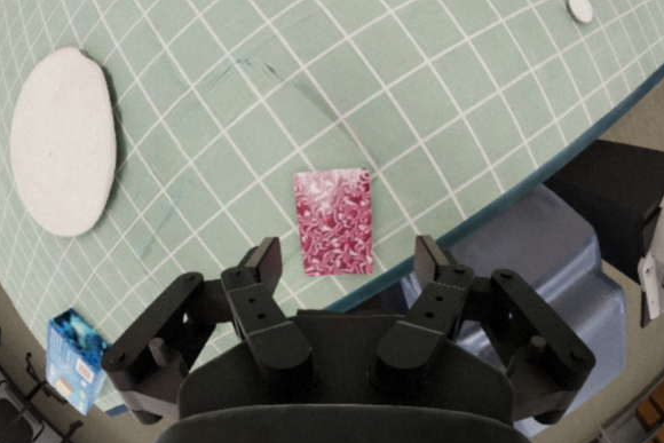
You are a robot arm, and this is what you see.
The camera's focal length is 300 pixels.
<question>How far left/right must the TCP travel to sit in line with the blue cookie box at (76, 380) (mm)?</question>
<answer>378 millimeters left</answer>
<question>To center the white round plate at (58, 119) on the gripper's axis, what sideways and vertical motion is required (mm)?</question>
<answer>299 millimeters left, 103 millimeters up</answer>
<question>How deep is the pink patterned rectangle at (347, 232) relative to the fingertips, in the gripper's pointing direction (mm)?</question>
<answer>71 millimeters</answer>
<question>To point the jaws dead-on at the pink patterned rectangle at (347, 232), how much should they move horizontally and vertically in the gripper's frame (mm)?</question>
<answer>1 millimeter left, 16 millimeters down</answer>
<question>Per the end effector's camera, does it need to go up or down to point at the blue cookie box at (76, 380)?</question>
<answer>Down</answer>
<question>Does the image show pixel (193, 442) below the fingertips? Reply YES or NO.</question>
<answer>YES</answer>
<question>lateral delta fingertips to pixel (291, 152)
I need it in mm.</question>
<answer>42 millimeters left</answer>
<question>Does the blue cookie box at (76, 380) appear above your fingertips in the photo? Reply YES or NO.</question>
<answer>NO</answer>
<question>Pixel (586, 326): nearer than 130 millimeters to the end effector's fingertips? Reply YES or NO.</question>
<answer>NO</answer>
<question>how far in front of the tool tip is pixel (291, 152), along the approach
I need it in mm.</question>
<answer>73 millimeters</answer>
